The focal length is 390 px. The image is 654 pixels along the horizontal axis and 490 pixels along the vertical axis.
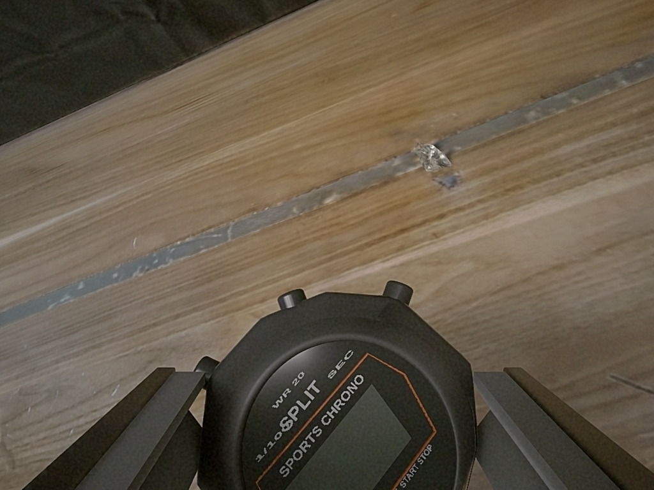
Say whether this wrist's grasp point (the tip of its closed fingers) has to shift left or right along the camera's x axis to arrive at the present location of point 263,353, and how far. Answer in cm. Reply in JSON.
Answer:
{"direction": "left", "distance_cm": 1.7}

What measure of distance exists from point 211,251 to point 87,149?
0.808 ft

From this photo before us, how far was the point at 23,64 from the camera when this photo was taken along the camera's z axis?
0.442 m

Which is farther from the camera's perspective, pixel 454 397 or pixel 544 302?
pixel 544 302

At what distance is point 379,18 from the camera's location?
0.406 meters

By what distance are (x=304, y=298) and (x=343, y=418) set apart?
0.029 m

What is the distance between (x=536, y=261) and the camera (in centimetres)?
25.3

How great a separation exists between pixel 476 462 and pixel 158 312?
0.254 metres

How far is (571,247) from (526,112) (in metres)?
0.117

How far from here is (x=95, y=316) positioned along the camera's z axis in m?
0.344

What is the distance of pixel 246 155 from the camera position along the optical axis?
376 mm

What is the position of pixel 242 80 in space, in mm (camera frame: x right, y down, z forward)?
(-92, -180, 430)

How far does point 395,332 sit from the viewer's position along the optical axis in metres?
0.091

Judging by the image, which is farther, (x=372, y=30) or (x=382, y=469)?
(x=372, y=30)

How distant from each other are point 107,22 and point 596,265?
1.655 ft

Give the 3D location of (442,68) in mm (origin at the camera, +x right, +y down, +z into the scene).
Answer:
(102, -157, 350)

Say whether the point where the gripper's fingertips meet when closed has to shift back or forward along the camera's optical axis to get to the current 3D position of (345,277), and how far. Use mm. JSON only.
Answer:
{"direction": "forward", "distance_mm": 186}

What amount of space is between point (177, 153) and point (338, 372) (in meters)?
0.376

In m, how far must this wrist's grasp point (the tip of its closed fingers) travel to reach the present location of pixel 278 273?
0.209

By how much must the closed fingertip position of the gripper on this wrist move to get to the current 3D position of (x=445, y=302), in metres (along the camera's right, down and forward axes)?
(0.075, -0.001, 0.157)

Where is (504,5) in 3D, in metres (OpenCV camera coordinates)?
(0.162, -0.220, 0.361)

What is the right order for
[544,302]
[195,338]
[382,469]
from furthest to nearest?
[195,338] > [544,302] > [382,469]

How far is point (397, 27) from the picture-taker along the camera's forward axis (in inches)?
15.42

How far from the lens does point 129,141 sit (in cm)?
44.2

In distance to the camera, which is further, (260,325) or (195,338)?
(195,338)

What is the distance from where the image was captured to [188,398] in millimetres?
82

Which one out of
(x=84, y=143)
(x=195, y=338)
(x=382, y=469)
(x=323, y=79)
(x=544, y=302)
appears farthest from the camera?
(x=84, y=143)
